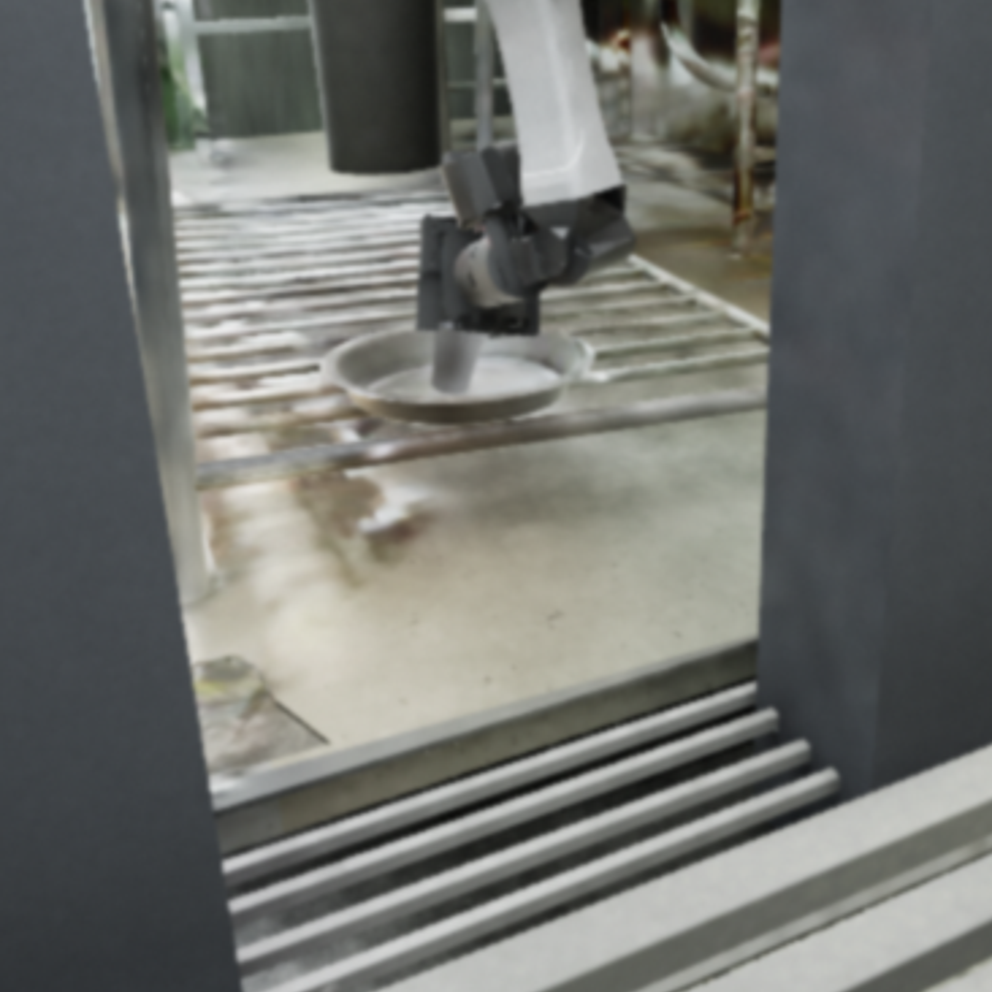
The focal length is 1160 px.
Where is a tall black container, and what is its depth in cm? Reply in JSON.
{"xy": [391, 55], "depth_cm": 283.4}
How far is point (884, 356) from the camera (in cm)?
68.3
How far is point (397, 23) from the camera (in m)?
2.81
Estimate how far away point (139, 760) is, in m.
0.55
